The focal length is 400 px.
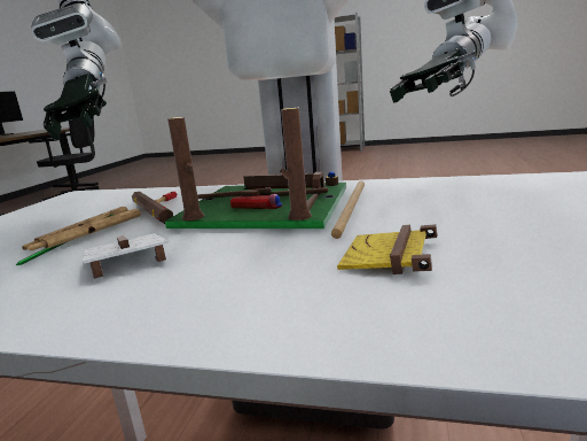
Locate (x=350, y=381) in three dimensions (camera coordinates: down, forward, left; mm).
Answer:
(109, 273, -38)

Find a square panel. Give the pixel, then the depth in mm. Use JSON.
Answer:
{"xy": [94, 254], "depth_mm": 494}

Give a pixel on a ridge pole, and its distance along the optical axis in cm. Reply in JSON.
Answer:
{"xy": [350, 206], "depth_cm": 61.4}

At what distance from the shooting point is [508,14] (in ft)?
2.359

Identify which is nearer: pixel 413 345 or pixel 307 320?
pixel 413 345

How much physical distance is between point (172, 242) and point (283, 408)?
2.567 ft

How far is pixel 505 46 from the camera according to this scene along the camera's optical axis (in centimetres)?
73.7

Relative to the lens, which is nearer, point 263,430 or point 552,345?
point 552,345

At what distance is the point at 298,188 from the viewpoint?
56.0cm

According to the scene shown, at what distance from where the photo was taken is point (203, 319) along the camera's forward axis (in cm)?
36.5

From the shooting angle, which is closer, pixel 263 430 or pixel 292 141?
pixel 292 141

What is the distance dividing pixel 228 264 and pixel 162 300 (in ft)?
0.309

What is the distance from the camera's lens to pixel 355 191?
693 mm

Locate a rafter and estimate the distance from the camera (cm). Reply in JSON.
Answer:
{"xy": [86, 231], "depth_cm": 62.1}

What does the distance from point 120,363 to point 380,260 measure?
0.853 feet

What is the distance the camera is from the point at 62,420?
128.2cm

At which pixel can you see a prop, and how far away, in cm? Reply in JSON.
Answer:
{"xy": [227, 193], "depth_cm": 70.7}

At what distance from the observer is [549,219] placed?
0.522m

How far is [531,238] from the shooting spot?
0.471 meters

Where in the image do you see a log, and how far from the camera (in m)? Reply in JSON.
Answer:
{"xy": [164, 213], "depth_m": 0.652}

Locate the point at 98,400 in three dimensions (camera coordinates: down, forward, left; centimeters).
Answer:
(60.3, 135.8, 65.7)

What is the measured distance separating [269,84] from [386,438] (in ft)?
3.295

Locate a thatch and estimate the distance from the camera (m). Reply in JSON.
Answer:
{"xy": [372, 254], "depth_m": 0.444}
